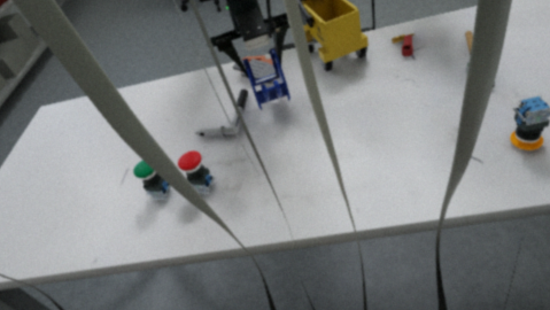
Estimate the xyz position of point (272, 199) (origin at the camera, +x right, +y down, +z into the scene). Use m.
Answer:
(-0.005, 0.071, 0.648)

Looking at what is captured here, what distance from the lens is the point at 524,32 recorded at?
0.784m

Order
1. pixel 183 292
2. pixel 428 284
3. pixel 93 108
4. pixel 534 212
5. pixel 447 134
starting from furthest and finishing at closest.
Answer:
1. pixel 183 292
2. pixel 428 284
3. pixel 93 108
4. pixel 447 134
5. pixel 534 212

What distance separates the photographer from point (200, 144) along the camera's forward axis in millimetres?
783

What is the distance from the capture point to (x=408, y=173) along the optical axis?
621mm

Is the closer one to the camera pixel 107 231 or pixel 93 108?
pixel 107 231

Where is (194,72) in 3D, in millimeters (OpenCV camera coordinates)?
(-206, -210, 976)

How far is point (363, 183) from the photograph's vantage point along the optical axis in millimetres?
629

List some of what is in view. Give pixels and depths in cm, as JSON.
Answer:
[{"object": "yellow button", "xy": [529, 119], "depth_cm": 55.8}, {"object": "bucket", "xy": [339, 21], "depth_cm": 76.0}, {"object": "red button", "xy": [194, 171], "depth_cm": 64.9}]

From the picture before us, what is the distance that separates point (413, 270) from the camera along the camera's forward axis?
50.90 inches

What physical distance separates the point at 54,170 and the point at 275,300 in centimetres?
81.4

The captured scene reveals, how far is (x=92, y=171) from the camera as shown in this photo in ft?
2.636

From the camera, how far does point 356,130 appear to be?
2.326 feet

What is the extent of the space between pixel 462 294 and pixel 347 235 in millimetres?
824

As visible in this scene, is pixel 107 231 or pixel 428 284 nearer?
pixel 107 231

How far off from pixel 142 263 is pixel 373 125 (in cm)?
45.2

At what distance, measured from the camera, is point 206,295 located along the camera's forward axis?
4.571ft

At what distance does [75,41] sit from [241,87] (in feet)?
1.895
